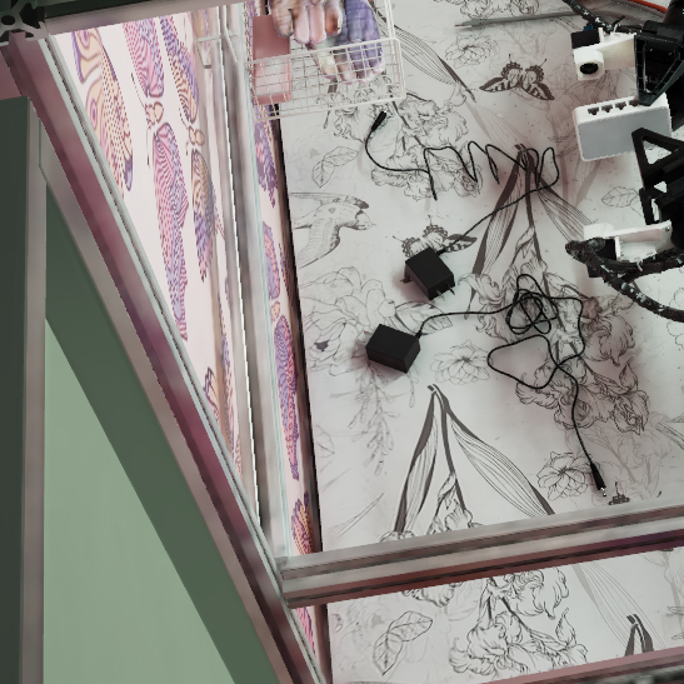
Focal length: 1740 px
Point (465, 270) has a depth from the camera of 6.3 feet.
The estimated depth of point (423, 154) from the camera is 6.5 feet.
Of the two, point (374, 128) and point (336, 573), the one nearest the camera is point (336, 573).
